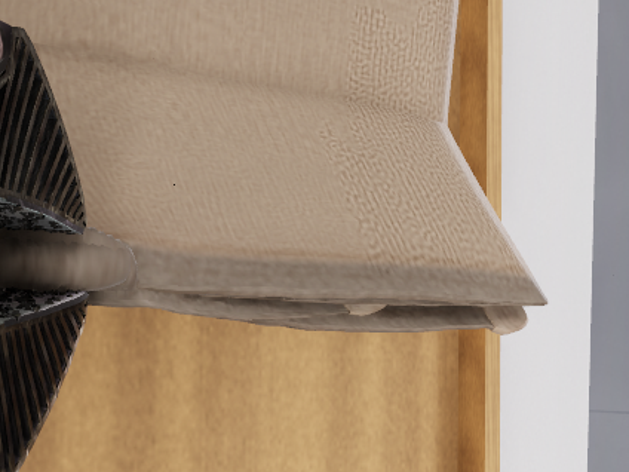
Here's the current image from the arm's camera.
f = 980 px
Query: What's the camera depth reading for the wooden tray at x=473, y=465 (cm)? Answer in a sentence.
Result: Its depth is about 39.7 centimetres.
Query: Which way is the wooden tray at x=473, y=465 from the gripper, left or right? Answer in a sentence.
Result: For the wooden tray at x=473, y=465, it's right.
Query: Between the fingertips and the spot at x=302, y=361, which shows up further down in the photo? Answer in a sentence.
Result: In the photo, the spot at x=302, y=361 appears further down.
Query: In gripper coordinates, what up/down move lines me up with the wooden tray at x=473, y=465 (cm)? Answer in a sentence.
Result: It's 7.5 centimetres down.
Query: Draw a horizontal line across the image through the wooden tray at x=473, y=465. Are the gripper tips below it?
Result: No.
